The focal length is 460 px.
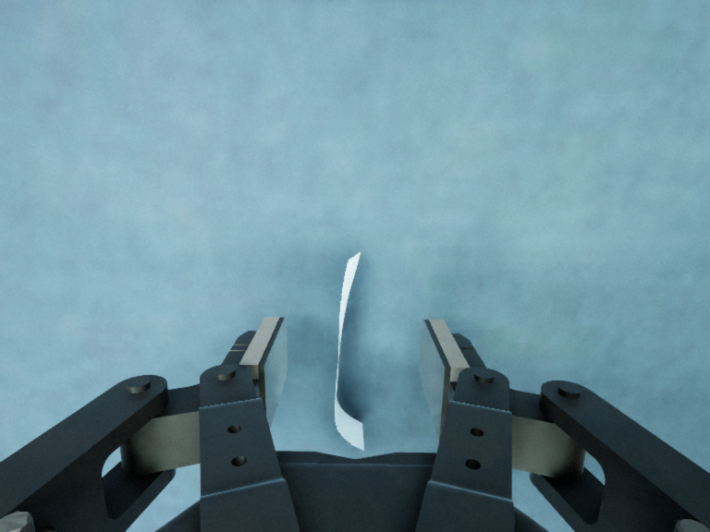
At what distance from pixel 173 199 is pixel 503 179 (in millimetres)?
115

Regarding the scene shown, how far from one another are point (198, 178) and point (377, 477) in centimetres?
11.8

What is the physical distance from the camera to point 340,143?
0.510 ft

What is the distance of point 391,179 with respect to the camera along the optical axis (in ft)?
0.521

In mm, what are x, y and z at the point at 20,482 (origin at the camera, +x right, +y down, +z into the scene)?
(-55, 36, 76)

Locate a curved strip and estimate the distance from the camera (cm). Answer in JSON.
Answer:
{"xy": [349, 430], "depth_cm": 17.2}

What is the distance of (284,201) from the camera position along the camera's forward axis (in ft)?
0.526

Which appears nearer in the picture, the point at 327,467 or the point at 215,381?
the point at 327,467

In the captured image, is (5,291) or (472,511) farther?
(5,291)

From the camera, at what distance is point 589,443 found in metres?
0.092

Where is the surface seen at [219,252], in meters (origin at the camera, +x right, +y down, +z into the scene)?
(-0.049, -0.005, 0.165)

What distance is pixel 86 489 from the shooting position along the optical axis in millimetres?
84

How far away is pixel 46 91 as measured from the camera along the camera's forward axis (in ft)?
0.494

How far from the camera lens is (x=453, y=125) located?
154mm

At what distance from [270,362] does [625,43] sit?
0.150 metres

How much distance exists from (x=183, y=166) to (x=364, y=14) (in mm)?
78

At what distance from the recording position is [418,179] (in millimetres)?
159

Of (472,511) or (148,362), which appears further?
(148,362)
